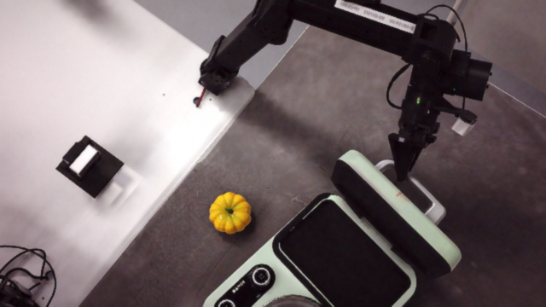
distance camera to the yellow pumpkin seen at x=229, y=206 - 114 centimeters
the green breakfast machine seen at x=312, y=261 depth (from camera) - 111 centimeters
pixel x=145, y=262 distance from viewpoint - 116 centimeters
